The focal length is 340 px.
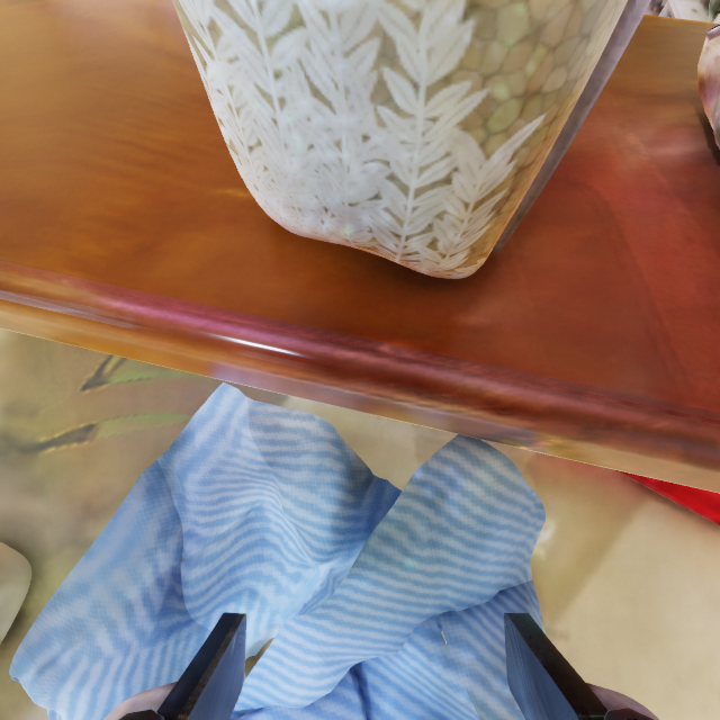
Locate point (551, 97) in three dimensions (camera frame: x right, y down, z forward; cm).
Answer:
(3.5, -4.8, 6.2)

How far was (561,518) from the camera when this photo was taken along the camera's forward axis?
23.3 cm

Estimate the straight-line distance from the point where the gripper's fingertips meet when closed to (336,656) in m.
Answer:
0.06

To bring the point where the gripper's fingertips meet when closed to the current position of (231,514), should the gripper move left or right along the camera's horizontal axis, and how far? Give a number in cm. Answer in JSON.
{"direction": "left", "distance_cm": 7.5}

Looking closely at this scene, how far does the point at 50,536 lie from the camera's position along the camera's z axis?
0.737ft

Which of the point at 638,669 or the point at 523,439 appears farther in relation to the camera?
the point at 638,669

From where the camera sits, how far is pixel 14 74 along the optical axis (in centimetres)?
17.3

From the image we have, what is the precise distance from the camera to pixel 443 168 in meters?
0.07

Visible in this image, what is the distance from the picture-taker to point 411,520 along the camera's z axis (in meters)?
0.14

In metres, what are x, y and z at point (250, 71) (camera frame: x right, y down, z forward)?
(-0.020, -0.052, 0.061)

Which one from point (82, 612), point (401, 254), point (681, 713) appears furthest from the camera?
point (681, 713)

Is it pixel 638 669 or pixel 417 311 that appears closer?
pixel 417 311

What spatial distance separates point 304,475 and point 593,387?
0.13 meters

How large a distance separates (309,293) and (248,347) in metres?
0.03

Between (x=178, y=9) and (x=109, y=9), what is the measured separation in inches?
8.97

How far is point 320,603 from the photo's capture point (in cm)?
18.6

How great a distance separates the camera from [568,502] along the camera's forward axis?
9.36 inches

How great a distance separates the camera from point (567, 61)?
0.06m

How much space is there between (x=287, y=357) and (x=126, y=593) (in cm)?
14.5

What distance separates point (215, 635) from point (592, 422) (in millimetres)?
127

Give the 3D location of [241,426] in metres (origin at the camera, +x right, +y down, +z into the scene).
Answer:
(-0.057, 0.032, 0.163)

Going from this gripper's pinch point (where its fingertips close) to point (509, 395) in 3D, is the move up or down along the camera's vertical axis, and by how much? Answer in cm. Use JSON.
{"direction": "up", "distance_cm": 7.8}

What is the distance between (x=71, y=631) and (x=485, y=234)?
21.7 centimetres

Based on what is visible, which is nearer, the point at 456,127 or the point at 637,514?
the point at 456,127

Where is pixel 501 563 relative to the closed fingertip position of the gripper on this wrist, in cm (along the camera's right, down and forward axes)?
(6.3, 0.8, 4.8)

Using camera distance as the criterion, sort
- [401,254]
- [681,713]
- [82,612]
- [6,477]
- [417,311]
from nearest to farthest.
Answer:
[401,254], [417,311], [82,612], [681,713], [6,477]

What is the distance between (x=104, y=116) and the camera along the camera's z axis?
0.16 m
